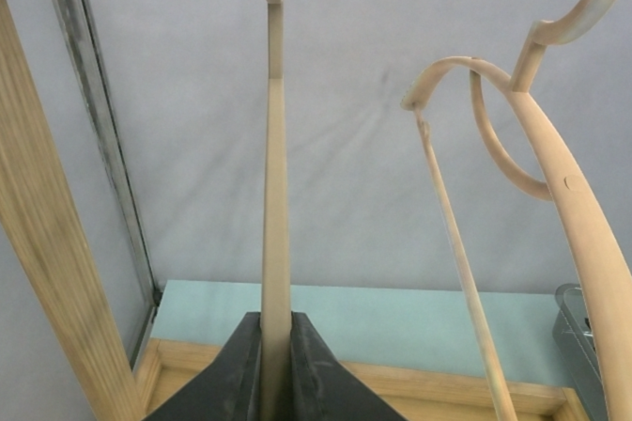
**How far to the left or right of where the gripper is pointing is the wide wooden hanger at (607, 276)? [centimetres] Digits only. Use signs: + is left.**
-10

